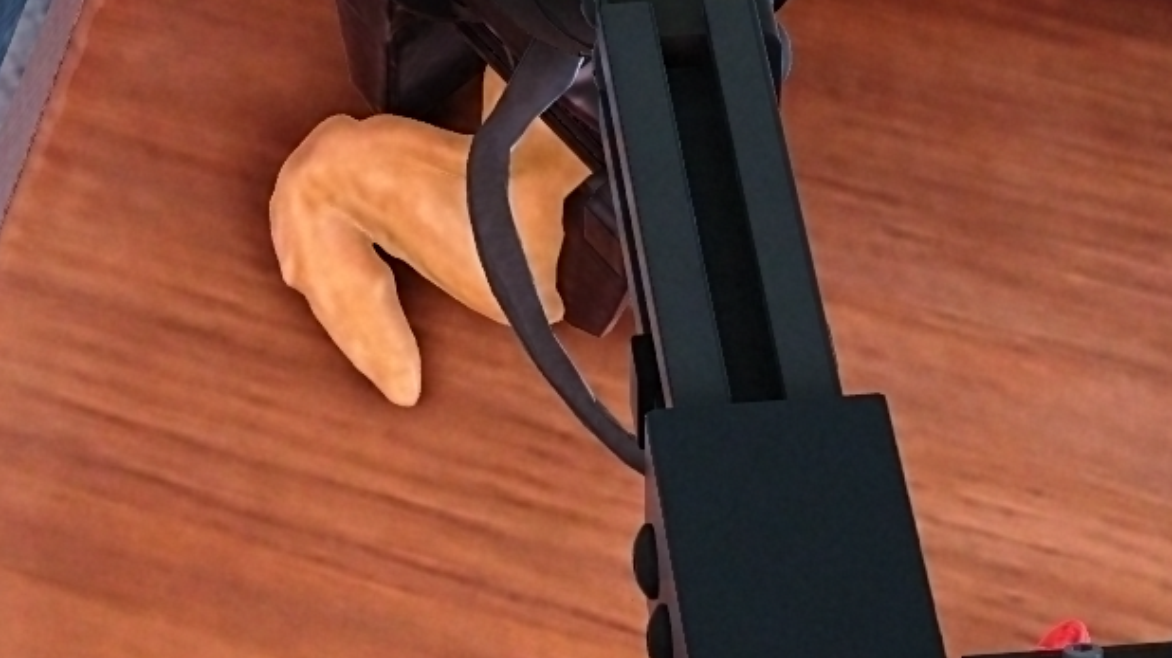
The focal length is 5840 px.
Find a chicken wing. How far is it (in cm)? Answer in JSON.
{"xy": [330, 258], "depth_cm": 97.2}
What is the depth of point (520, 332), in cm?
76.9
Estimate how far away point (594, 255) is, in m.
0.943
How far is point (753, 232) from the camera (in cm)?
70.2
